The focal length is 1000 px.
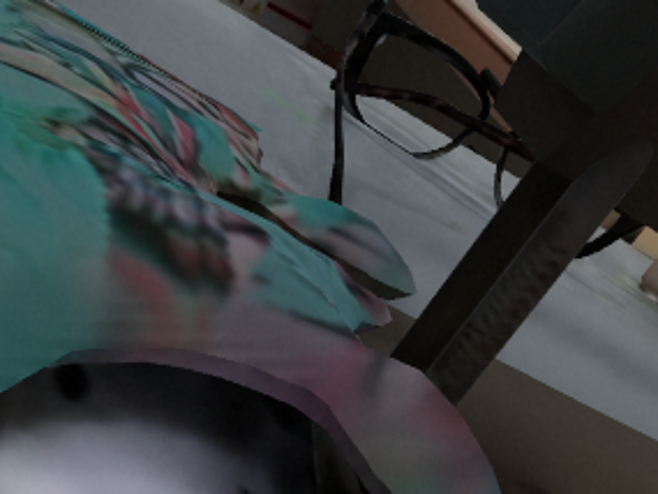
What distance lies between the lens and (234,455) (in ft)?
0.527

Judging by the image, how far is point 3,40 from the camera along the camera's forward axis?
0.621 ft

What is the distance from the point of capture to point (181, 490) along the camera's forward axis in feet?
0.476

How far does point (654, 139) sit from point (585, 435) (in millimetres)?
136

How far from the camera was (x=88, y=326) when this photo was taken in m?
0.128

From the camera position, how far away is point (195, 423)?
0.531 ft

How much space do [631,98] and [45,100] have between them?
9.4cm

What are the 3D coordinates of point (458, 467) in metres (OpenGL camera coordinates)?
(0.018, -0.030, -0.135)

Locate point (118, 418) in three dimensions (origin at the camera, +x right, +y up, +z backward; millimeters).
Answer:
(-32, -26, -151)

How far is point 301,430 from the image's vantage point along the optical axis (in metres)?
0.180

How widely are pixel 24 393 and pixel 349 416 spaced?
0.047 metres

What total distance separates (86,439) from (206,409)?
2.9 centimetres

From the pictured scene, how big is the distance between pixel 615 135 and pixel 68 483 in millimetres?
91

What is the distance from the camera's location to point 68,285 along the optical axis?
0.128 m

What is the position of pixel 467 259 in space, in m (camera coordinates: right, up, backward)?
(0.024, -0.002, -0.172)

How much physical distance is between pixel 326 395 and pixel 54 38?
0.110m

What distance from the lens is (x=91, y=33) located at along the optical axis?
23.5 cm

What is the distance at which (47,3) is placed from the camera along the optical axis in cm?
23.8
